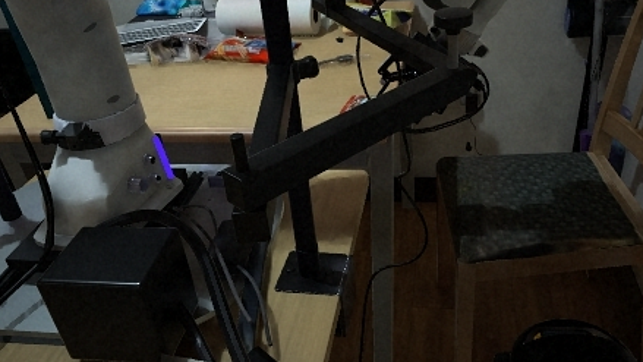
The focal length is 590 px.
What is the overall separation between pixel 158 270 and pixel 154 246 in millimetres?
31

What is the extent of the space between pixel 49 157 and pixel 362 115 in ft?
3.683

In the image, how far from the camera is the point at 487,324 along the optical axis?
67.34 inches

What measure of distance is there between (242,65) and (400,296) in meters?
0.865

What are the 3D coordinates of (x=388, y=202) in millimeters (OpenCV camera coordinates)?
(143, 47, 1246)

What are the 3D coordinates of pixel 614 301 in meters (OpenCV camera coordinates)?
(0.870, 0.357, 1.733)

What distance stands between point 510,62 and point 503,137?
27.7 cm

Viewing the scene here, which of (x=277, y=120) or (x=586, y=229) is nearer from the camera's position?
(x=277, y=120)

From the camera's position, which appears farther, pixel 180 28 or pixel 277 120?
pixel 180 28

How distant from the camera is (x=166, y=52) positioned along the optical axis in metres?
1.581

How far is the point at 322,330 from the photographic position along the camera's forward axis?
2.207 feet

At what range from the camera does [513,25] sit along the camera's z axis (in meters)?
1.859

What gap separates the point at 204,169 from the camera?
3.298 ft

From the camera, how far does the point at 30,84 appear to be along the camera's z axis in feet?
6.991

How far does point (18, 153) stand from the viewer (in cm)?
135.6

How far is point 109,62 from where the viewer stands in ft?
2.527

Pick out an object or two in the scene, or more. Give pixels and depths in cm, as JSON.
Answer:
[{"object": "red packet", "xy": [243, 56], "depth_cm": 151.1}, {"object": "wooden chair", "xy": [571, 195], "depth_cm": 137.5}, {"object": "clear plastic bag", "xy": [194, 52], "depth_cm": 155.3}, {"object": "black box", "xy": [144, 267], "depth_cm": 60.7}]

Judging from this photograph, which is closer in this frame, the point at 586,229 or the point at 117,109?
the point at 117,109
